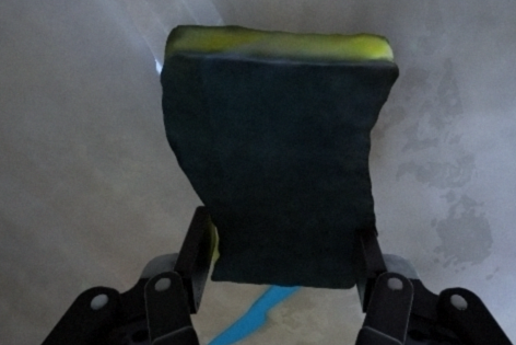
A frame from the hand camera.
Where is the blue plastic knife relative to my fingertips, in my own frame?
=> left 0.021 metres; down 0.157 metres; forward 0.064 metres
